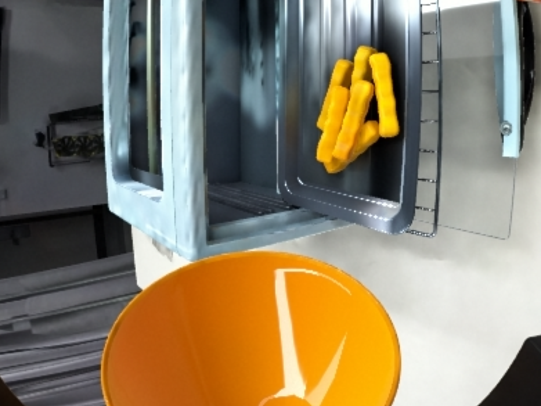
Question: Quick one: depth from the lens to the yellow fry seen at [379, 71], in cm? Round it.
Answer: ~25 centimeters.

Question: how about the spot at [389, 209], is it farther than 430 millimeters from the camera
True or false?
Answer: False.

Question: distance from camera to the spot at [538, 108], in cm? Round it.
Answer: ~27 centimeters.

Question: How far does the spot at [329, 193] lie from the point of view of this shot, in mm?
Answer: ~317 millimeters.

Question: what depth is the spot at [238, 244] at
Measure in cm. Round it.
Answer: ~30 centimeters.

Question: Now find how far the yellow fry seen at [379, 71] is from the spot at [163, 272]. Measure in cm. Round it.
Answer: ~71 centimeters.

